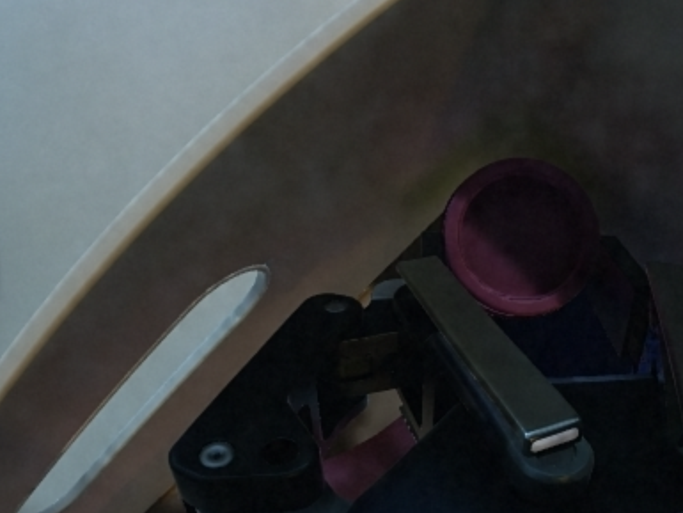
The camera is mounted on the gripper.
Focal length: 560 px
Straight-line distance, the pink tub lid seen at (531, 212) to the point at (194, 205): 11 cm.
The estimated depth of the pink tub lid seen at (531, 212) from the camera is 16 cm.
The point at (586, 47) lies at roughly 11 cm from the camera.
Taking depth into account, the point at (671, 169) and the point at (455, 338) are 8 cm apart.
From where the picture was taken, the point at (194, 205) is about 8 cm away.
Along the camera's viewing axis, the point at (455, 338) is 9 cm out.
